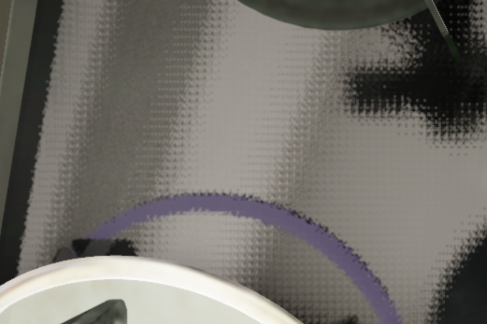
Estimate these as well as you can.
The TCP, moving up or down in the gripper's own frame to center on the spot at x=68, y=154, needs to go 1.7 cm down.
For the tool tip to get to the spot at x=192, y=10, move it 5.8 cm to the left, 4.3 cm up and 17.9 cm forward.
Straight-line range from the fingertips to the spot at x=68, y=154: 21.8 cm.
